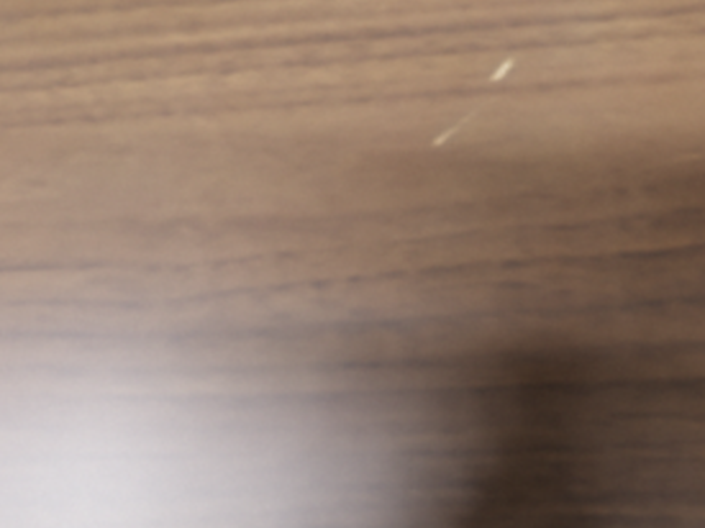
Can you tell how far the spot at pixel (588, 352) is from the camera? Roughly is fine. Don't use digits.
nineteen centimetres
Roughly how far is the spot at pixel (106, 119) from the spot at pixel (298, 16) in the actual scene? Roughly is fine. Don't use digits.
four centimetres
Quick one: depth of the spot at pixel (224, 396)? Roughly is fine. Don't use digits.
nineteen centimetres
What's the camera depth reading for the spot at pixel (106, 119)? Roughly is fine. Don't use digits.
twenty centimetres
